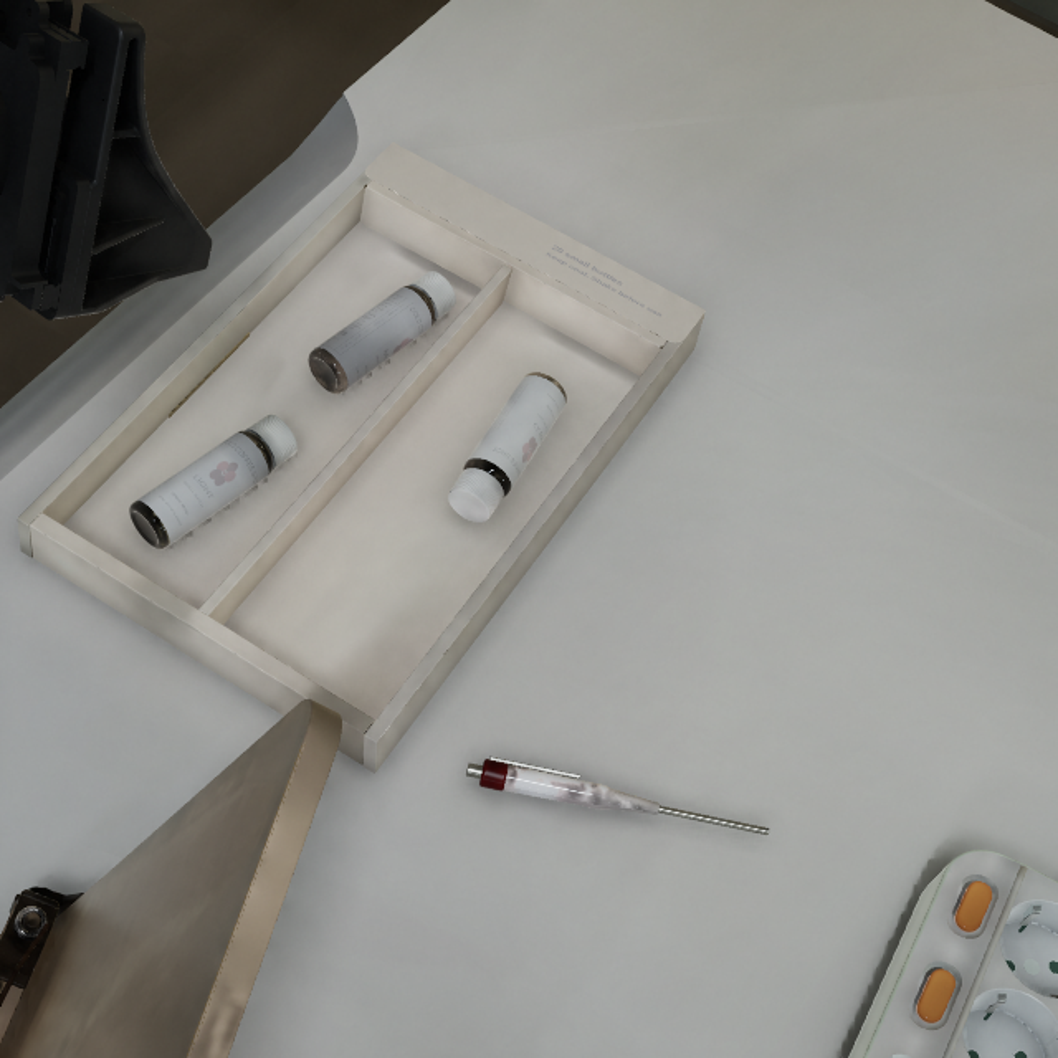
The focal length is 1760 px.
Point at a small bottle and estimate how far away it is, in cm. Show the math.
Pixel: (376, 324)
Opposite edges: (316, 379), (428, 297)
Size in pixels = sqrt((428 - 316)^2 + (379 - 297)^2) = 139 px
Actual size ≈ 6.6 cm
Depth = focal length * actual size / size in pixels = 1760 * 6.6 / 139 = 83.6 cm
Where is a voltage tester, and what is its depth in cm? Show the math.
Pixel: (602, 795)
Opposite edges: (468, 768), (768, 828)
Size in pixels = sqrt((768 - 468)^2 + (828 - 768)^2) = 306 px
Actual size ≈ 12.5 cm
Depth = focal length * actual size / size in pixels = 1760 * 12.5 / 306 = 71.9 cm
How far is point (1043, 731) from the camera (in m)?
0.771
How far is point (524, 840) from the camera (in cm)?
71.0
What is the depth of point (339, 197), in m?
0.854
